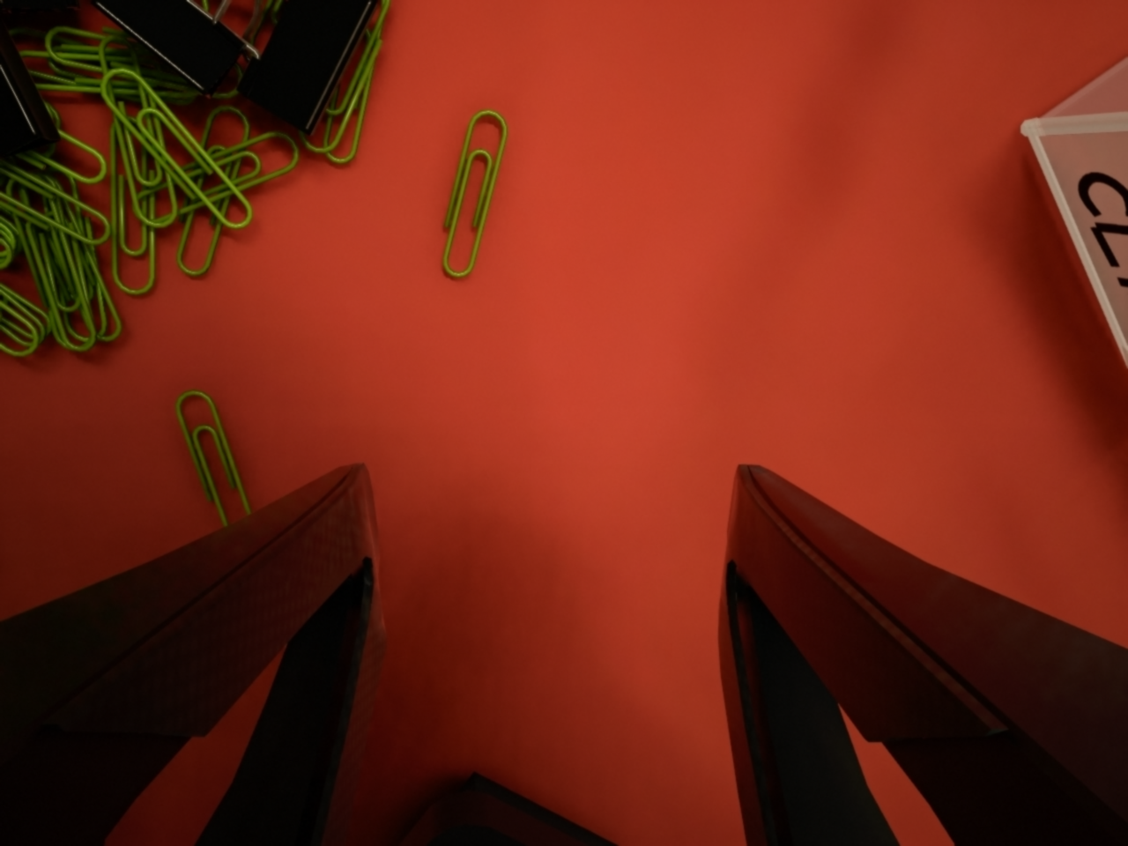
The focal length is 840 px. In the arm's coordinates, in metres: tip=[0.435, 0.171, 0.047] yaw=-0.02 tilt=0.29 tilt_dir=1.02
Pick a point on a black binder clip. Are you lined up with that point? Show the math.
Black binder clip: pixel (328, 35)
Going straight down, the gripper lands at: (500, 374)
Offset right in the image ≈ -0.028 m
Offset up in the image ≈ 0.060 m
Image right, in the arm's axes = (cos(yaw), sin(yaw)) = (cos(-0.02), sin(-0.02)) = (1.000, -0.020)
Image up, in the arm's axes = (-sin(yaw), cos(yaw)) = (0.020, 1.000)
Move = offset right · image right + offset up · image up = -0.028 · (1.000, -0.020) + 0.060 · (0.020, 1.000) = (-0.027, 0.061) m
Goal = tip + move = (0.435, 0.171) + (-0.027, 0.061) = (0.408, 0.232) m
Length of the move = √((-0.027)² + 0.061²) = 0.067 m
Lined up (within 0.02 m)? 0.067 ≥ 0.02, so no
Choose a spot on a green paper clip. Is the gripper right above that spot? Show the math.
Green paper clip: pixel (233, 148)
Going straight down, the gripper lands at: (500, 374)
Offset right in the image ≈ -0.047 m
Offset up in the image ≈ 0.043 m
Image right, in the arm's axes = (cos(yaw), sin(yaw)) = (cos(-0.02), sin(-0.02)) = (1.000, -0.020)
Image up, in the arm's axes = (-sin(yaw), cos(yaw)) = (0.020, 1.000)
Move = offset right · image right + offset up · image up = -0.047 · (1.000, -0.020) + 0.043 · (0.020, 1.000) = (-0.046, 0.044) m
Goal = tip + move = (0.435, 0.171) + (-0.046, 0.044) = (0.389, 0.215) m
Length of the move = √((-0.046)² + 0.044²) = 0.064 m
Lined up (within 0.02 m)? 0.064 ≥ 0.02, so no
